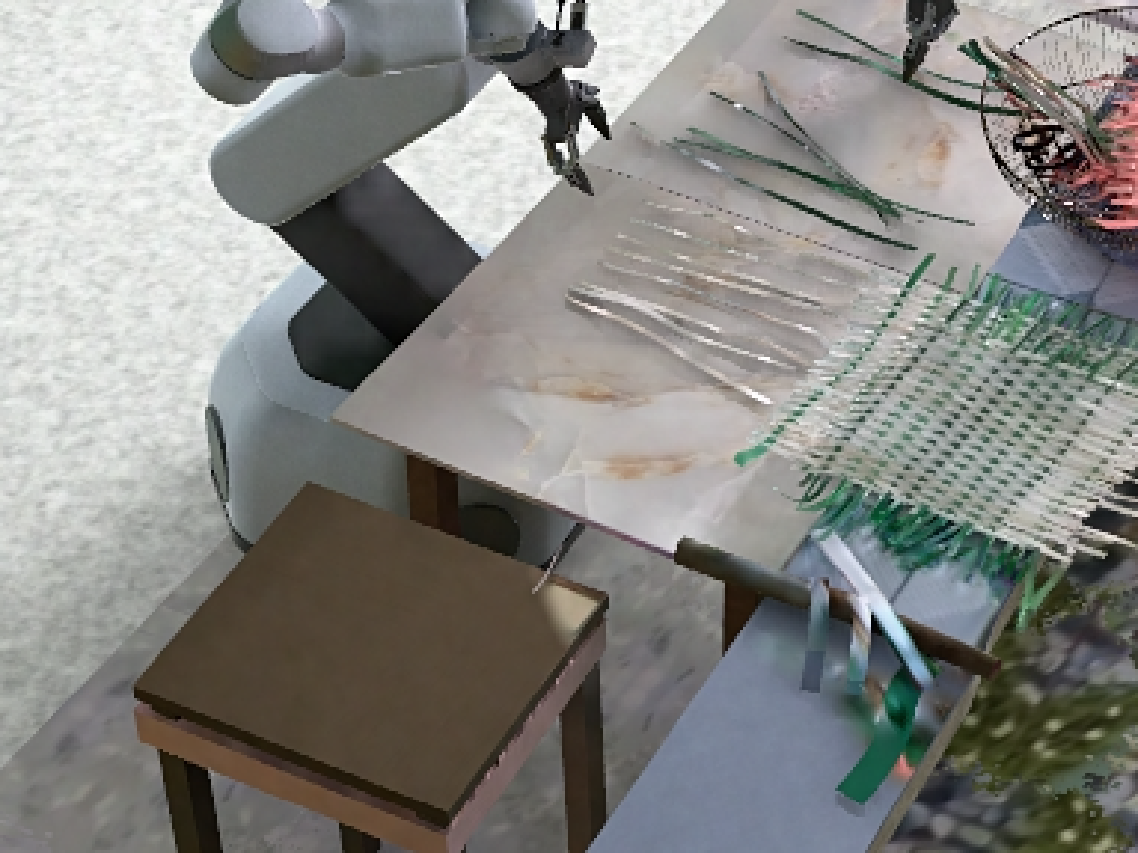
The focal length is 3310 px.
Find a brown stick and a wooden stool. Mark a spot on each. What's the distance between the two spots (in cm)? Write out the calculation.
Brown stick: at (794, 586), depth ≈ 356.6 cm
Wooden stool: at (417, 643), depth ≈ 369.6 cm
Difference in the image plane ≈ 43.3 cm
Depth difference = 369.6 - 356.6 = 13.0 cm
Total distance = √(difference in the image plane² + depth difference²) = √(43.3² + 13.0²) = 45.2 cm
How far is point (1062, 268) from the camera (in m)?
4.018
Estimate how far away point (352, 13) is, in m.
3.671
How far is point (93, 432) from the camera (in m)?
4.853
